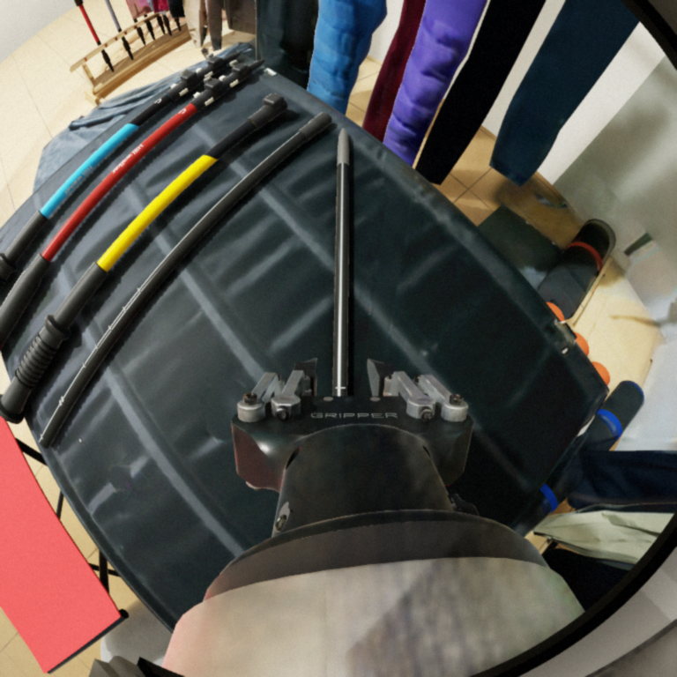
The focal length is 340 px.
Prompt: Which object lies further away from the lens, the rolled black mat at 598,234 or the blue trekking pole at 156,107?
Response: The rolled black mat

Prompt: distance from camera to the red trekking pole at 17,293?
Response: 0.272 meters

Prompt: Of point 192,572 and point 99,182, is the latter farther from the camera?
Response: Yes

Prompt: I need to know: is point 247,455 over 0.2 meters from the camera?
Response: No

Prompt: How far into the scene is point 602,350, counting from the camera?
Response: 0.857 meters

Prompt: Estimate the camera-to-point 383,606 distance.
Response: 0.026 meters

